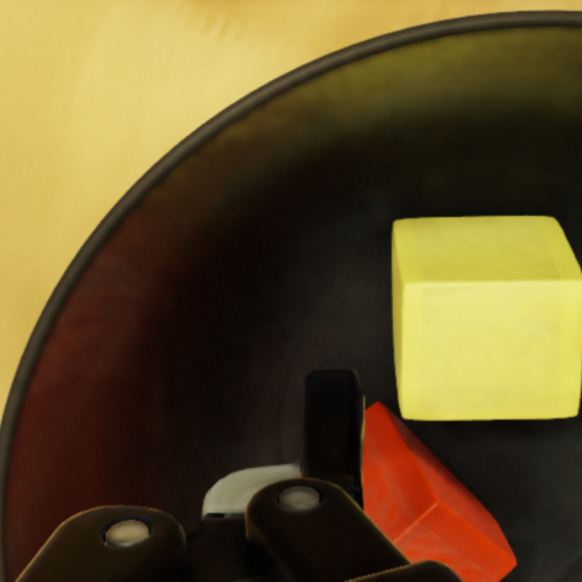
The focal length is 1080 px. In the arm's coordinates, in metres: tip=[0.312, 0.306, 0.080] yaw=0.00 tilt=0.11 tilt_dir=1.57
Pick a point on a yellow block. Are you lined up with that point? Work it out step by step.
Yellow block: at (481, 321)
Spot straight below the gripper: (494, 354)
Error right in the picture: about -0.003 m
Error up in the picture: about 0.006 m
Picture right, in the arm's axes = (cos(yaw), sin(yaw)) = (cos(0.00), sin(0.00)) = (1.000, 0.000)
Picture up, in the arm's axes = (-sin(yaw), cos(yaw)) = (0.000, 1.000)
Move = error right * picture right + error up * picture up = -0.003 * (1.000, 0.000) + 0.006 * (0.000, 1.000) = (-0.003, 0.006) m
Goal = tip + move = (0.312, 0.306) + (-0.003, 0.006) = (0.309, 0.312) m
Distance to move = sqrt((-0.003)^2 + 0.006^2) = 0.007 m
Lined up (within 0.02 m)? 0.007 < 0.02, so yes
